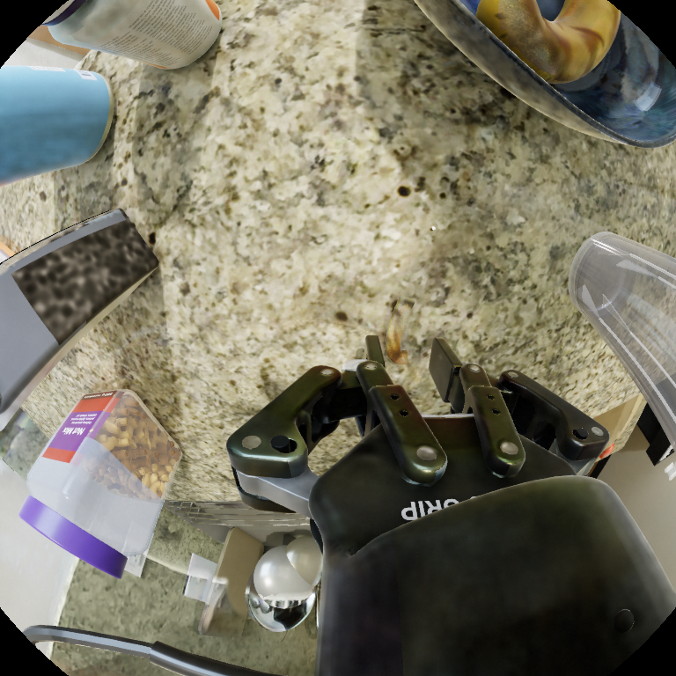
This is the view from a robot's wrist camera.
### Does the camera see the shiny silver container at (276, 601) from a shorter distance than pixel (57, 318)? True or false?
False

### How far is the shiny silver container at (276, 601) to the clear jar at (101, 466), in centimetres? Answer in a sentence.
The vector from the shiny silver container at (276, 601) to the clear jar at (101, 466) has a length of 56.0cm.

### Can you see whether the black pepper mill at (45, 311) or the clear jar at (101, 466) is farther from the camera? Answer in a sentence.
Looking at the black pepper mill at (45, 311) and the clear jar at (101, 466), the one further back is the clear jar.

### What's the z-distance of pixel (378, 422) from the camera, in centimetres? Answer in a sentence.
Judging by eye, pixel (378, 422) is 10.1cm from the camera.

### Identify whichever of pixel (373, 655) and pixel (592, 124) lies farther from the camera. Answer in a sentence.
Of pixel (373, 655) and pixel (592, 124), the camera is farther from pixel (592, 124).

### Tell me the distance from the viewpoint to pixel (139, 248). (Unit: centimetres) Answer in a sentence.
The distance between the lens and pixel (139, 248) is 15.4cm.

